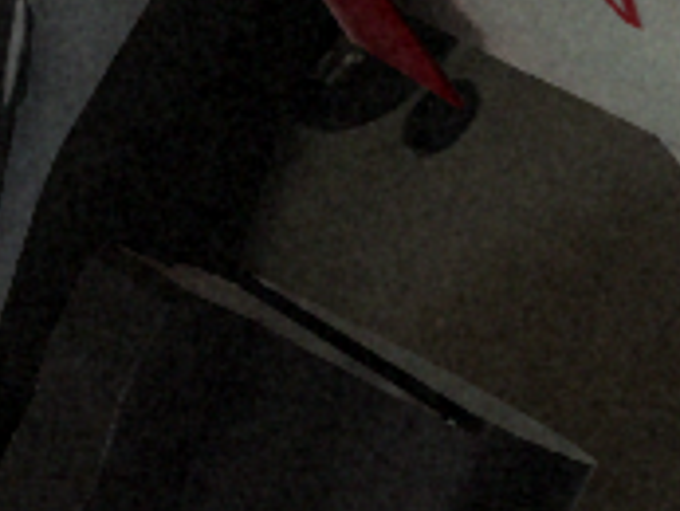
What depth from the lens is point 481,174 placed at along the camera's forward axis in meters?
0.68

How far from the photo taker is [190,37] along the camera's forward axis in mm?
798

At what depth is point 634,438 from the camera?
0.58 m

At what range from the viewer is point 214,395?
0.933 ft

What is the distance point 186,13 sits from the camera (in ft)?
2.66

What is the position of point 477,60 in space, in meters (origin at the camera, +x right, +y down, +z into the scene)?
(0.039, -0.055, 0.707)

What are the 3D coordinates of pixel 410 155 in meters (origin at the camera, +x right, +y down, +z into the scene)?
(0.020, -0.028, 0.700)

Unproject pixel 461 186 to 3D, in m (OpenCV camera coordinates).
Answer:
(0.033, -0.019, 0.679)

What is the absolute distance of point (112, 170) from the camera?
0.78 m

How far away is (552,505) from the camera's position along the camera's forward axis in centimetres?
29.4

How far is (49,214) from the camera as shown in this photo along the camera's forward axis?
30.85 inches

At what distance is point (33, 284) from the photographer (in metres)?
0.77
